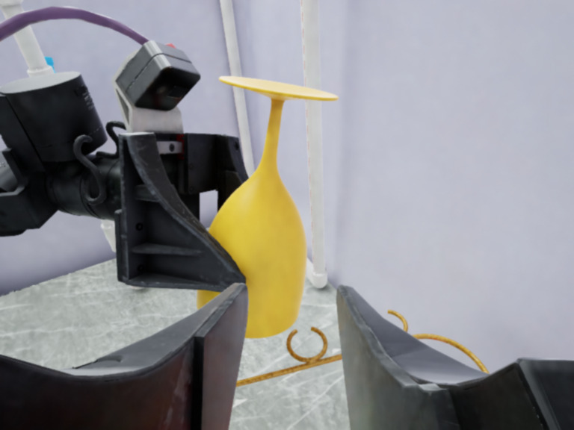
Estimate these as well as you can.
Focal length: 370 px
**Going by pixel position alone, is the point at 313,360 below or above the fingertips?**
Below

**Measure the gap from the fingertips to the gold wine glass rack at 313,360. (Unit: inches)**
About 7.3 in

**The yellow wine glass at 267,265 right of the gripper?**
No

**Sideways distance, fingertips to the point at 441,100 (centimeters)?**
16.6 cm to the right

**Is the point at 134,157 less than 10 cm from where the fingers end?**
No

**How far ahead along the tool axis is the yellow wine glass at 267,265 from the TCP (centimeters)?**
About 6.5 cm

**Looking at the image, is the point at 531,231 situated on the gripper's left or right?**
Right

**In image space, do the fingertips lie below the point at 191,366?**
No

